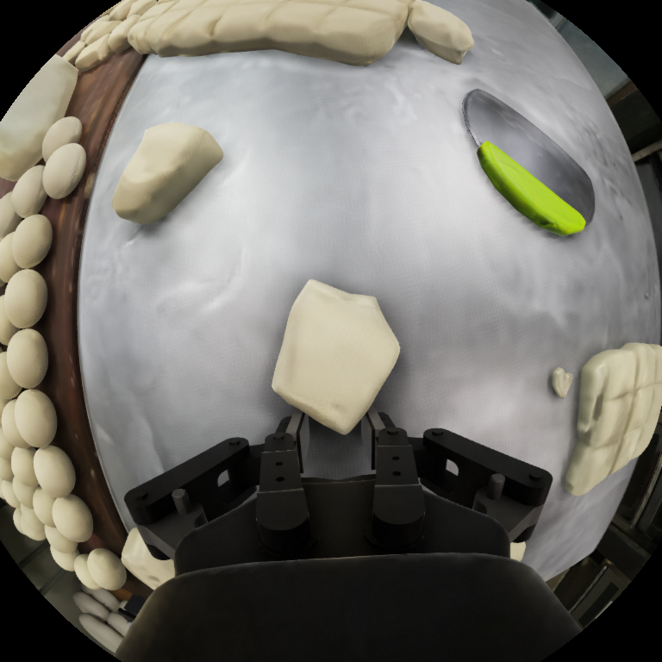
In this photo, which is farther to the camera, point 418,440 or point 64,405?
point 64,405

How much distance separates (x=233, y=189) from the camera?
15.4 centimetres

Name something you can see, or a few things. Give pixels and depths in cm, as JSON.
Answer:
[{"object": "cream dough ball", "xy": [69, 178], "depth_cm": 13.8}, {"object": "dough scraper", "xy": [506, 156], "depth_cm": 13.9}]

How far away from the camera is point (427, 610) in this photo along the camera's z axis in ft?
0.04

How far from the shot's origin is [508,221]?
15.5 centimetres

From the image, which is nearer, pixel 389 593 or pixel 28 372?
pixel 389 593

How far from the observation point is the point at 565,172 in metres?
0.15

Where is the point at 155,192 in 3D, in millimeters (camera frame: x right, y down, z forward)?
(-108, -85, 126)

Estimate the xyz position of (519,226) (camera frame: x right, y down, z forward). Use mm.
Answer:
(140, -78, 156)

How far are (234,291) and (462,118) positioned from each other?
22.1cm

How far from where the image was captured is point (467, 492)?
3.00 inches

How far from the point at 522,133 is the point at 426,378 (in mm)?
231

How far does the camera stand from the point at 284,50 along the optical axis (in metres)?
0.14

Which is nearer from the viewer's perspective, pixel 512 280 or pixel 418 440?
pixel 418 440

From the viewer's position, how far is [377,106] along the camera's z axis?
0.15 meters

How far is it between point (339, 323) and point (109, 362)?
18.2 centimetres

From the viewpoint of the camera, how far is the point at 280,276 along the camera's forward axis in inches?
6.19

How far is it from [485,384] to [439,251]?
94 millimetres
